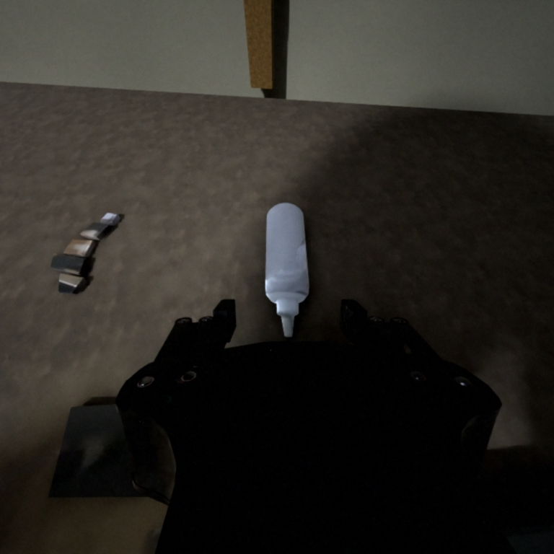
(1) Which of these is closer to the viewer: the spot at (68, 265) or the spot at (513, 42)?
Solution: the spot at (68, 265)
(2) Which of these is closer to the viewer: the spot at (312, 437) or the white squeeze bottle at (281, 249)?
Solution: the spot at (312, 437)
(3) Which of these is closer to the viewer: the spot at (288, 267) or the spot at (437, 40)?
Solution: the spot at (288, 267)
(4) Which of these is closer to the viewer: the spot at (107, 41) or the spot at (300, 280)?
Solution: the spot at (300, 280)
(5) How distant is the white squeeze bottle at (281, 249) from the spot at (312, 437)?
Solution: 15.1 cm
